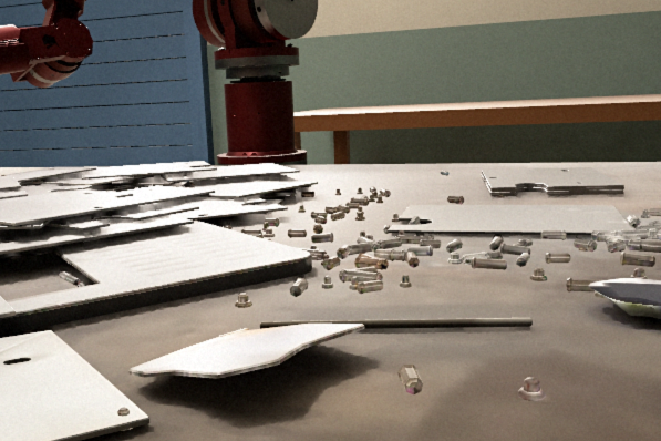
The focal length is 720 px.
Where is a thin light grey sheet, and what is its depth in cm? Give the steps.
Location: (244, 345)
Edge pixels: (138, 375), (362, 324)
Apparent size = √((362 - 138)² + (375 - 324)²) = 230 px
Actual size ≈ 4.4 cm
Depth = focal length × actual size / apparent size = 720 × 4.4 / 230 = 13.8 cm
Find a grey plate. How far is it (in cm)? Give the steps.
Location: (460, 219)
Edge pixels: (398, 219), (625, 219)
Apparent size = 625 - 398 = 227 px
Actual size ≈ 8.3 cm
Depth = focal length × actual size / apparent size = 720 × 8.3 / 227 = 26.3 cm
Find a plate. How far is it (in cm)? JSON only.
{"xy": [29, 214], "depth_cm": 25.3}
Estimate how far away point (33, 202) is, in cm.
28.7
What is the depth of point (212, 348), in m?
0.143
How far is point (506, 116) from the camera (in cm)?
166.4
